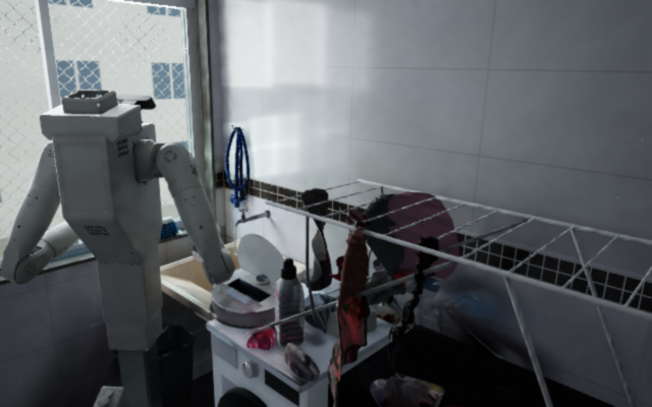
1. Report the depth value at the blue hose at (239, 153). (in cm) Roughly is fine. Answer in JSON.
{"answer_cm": 260}
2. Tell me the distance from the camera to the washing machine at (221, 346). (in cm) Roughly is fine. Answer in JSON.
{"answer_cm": 191}
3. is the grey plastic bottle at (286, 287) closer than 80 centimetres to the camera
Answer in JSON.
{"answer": false}
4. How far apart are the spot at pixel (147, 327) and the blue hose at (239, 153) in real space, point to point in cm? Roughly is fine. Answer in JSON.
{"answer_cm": 106}
